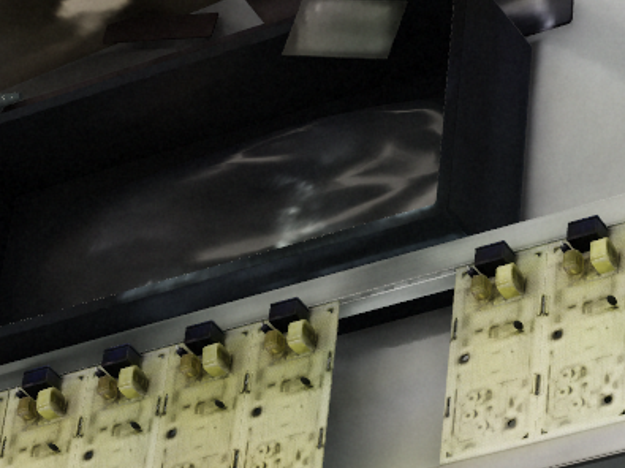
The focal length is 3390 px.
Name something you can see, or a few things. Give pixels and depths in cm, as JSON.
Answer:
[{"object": "cream circuit board", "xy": [220, 396], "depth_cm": 220.2}, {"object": "dark box", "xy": [481, 160], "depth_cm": 221.2}]

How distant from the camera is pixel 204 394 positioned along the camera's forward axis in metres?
2.211

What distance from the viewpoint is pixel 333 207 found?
2.279 meters

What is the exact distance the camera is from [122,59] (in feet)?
8.396

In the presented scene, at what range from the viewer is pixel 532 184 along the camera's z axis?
2.253 metres

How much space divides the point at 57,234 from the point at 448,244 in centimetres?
35.9

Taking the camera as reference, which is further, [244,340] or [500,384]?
[244,340]

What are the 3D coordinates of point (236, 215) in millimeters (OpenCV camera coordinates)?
(-52, -12, 2313)

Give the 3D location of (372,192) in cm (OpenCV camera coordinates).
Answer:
(4.0, -2.8, 227.4)

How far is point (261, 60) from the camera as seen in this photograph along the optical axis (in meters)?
2.360

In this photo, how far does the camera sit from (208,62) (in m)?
2.367

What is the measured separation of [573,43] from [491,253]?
243mm

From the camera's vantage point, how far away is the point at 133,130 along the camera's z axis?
2.436m

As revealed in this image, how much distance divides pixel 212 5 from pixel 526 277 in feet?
1.667

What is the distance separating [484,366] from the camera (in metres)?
2.095

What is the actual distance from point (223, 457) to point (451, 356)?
16.7 centimetres
